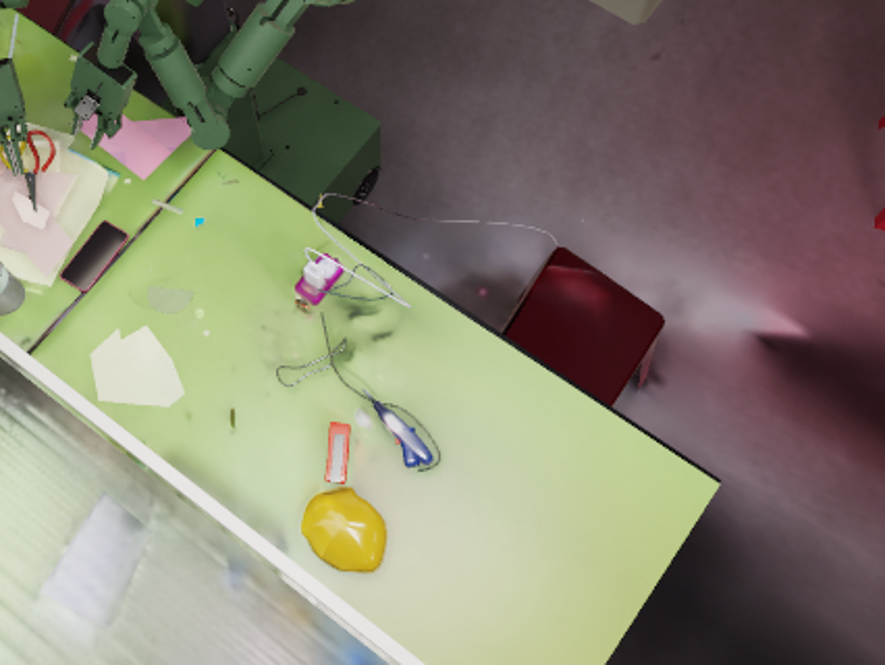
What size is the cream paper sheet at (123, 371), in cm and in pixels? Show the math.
True size: about 15.6 cm
Edge pixels: (93, 377), (171, 362)
Size in the image = sqrt((171 - 93)^2 + (377 - 362)^2) = 79 px
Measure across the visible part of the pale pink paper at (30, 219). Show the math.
True size: about 9.6 cm
Edge pixels: (11, 236), (46, 206)
Size in the image = sqrt((46 - 11)^2 + (236 - 206)^2) = 46 px
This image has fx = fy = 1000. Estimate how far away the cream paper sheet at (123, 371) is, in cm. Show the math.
Distance from the camera = focal length * true size / size in the image = 1000 * 15.6 / 79 = 197.5 cm
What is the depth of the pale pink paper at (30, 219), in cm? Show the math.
Distance from the camera = focal length * true size / size in the image = 1000 * 9.6 / 46 = 208.7 cm
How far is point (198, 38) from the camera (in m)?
2.148
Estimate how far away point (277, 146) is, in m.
2.753
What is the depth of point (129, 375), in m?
1.980
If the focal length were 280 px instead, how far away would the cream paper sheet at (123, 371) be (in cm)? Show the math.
Distance from the camera = focal length * true size / size in the image = 280 * 15.6 / 79 = 55.3 cm
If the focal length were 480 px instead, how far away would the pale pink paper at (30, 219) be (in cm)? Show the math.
Distance from the camera = focal length * true size / size in the image = 480 * 9.6 / 46 = 100.2 cm
